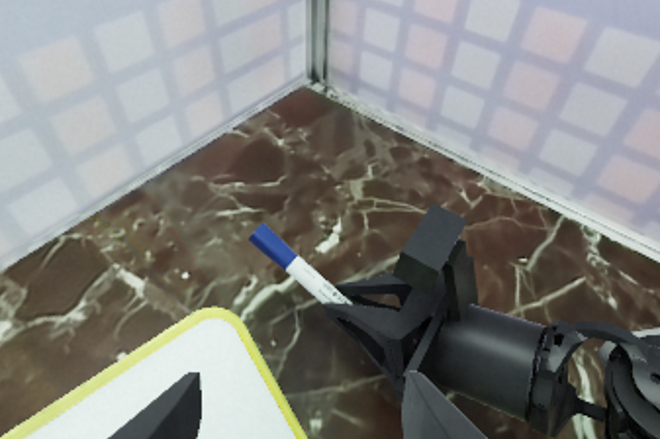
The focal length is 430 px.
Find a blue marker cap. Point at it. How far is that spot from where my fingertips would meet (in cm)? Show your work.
Where the fingertips would meet: pixel (302, 391), depth ≈ 10.5 cm
Blue marker cap: pixel (286, 257), depth ≈ 34.4 cm
Ahead = object depth - fingertip depth = 34.4 - 10.5 = 23.9 cm
Right of the fingertips ≈ -2.3 cm
Down from the fingertips ≈ 0.6 cm
Distance = sqrt(ahead^2 + right^2 + down^2) = sqrt(23.9^2 + (-2.3)^2 + 0.6^2) = 24.0 cm
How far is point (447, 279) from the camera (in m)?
0.236
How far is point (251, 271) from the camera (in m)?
0.453
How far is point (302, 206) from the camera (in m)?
0.519
